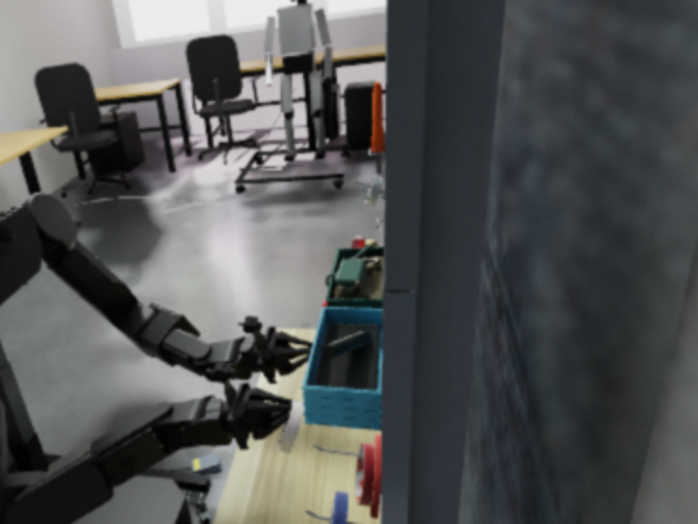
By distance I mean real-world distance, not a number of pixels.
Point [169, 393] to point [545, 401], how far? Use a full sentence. The vector from point [169, 393] to point [545, 401] has a length of 200.0cm.
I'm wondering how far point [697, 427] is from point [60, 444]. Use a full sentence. The vector from point [60, 444] to point [697, 427] has a length of 225.3cm.
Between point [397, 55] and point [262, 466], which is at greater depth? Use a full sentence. Of point [397, 55] and point [262, 466], the one with the larger depth is point [262, 466].
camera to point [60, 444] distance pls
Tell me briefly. Point [60, 444] sits 209.9cm from the camera.
